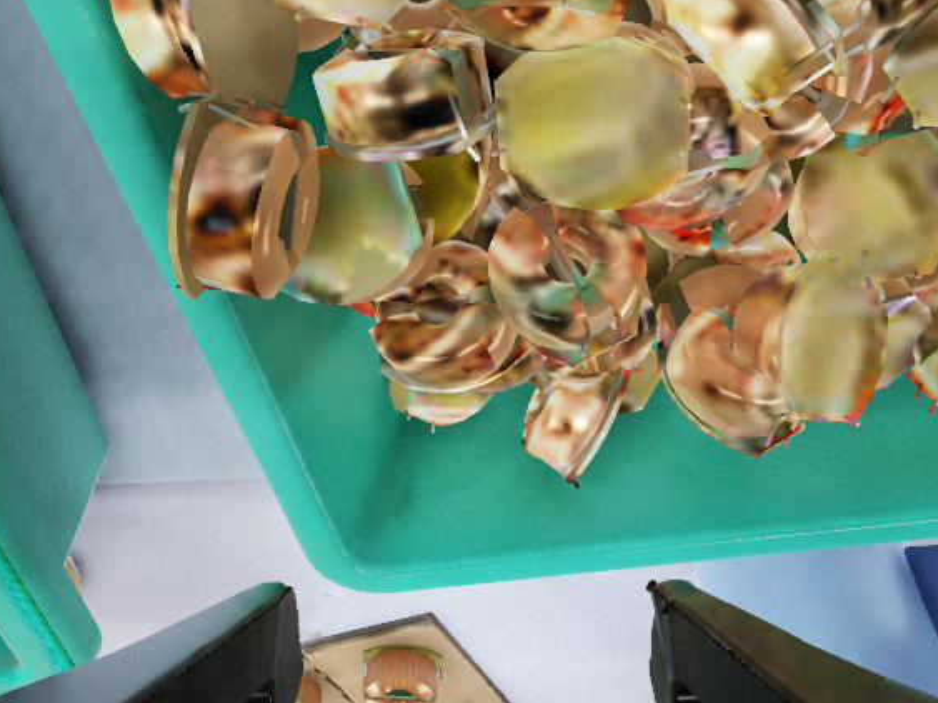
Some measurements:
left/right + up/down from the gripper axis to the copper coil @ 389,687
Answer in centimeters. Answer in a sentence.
Shift it 3.7 centimetres to the left and 14.3 centimetres down.
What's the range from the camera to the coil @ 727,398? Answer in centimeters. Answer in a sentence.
That's 14.9 centimetres.
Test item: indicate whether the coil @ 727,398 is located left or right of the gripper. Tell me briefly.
Right, judging by the image.
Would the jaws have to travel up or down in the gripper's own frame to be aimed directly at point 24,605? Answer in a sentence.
In the gripper's frame, pointing straight at point 24,605 requires the gripper to move down.
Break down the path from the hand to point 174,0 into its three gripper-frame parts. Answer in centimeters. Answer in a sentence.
You'd move 4.3 centimetres to the left, 8.3 centimetres up and 2.6 centimetres forward.
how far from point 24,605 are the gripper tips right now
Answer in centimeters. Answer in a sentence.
Point 24,605 is 12.4 centimetres away.
